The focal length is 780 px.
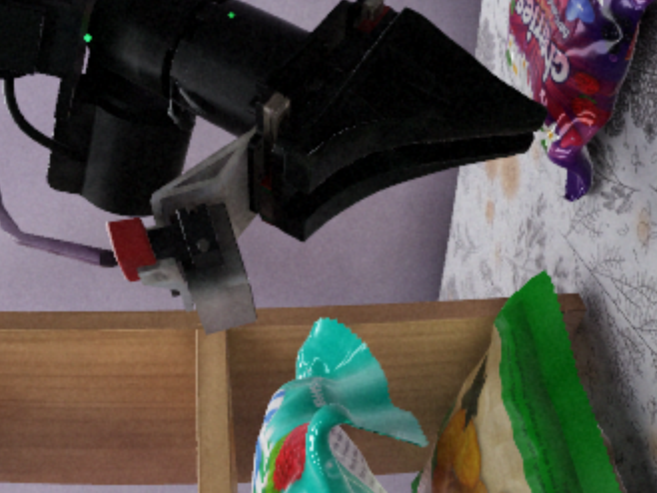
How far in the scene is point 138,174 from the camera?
38.3 centimetres

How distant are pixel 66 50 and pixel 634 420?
32.8 cm

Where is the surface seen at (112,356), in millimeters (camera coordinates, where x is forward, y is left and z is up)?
(415, 118, -61)

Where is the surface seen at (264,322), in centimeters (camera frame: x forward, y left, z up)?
(40.9, 3.3, -4.0)

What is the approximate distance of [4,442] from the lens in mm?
485

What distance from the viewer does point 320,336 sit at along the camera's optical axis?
0.25 metres

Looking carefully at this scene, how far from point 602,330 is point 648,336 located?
0.05 m

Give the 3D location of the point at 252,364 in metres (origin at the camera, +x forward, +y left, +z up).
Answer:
(0.432, 0.042, -0.066)

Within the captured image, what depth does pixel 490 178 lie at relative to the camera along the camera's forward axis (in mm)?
593

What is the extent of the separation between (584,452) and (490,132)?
16.0cm

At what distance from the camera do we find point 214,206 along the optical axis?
1.015 ft

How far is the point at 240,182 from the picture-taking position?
0.32m

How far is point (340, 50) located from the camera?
0.33m

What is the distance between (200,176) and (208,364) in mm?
121

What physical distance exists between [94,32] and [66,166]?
75mm

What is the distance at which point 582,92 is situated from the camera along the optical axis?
1.250 ft

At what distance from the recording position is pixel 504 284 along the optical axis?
56.9 centimetres
